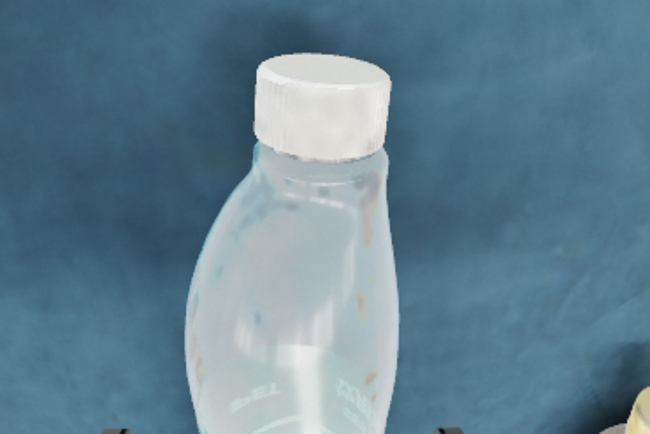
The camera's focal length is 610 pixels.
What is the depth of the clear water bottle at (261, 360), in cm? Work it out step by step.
True size ~ 5.8 cm
Endpoints: (186, 356), (396, 368)
Size in pixels = sqrt((396 - 186)**2 + (368 - 356)**2) = 210 px
Distance = focal length * true size / size in pixels = 610 * 5.8 / 210 = 16.8 cm
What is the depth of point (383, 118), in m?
0.130
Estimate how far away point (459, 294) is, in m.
0.207
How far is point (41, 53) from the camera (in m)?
0.155
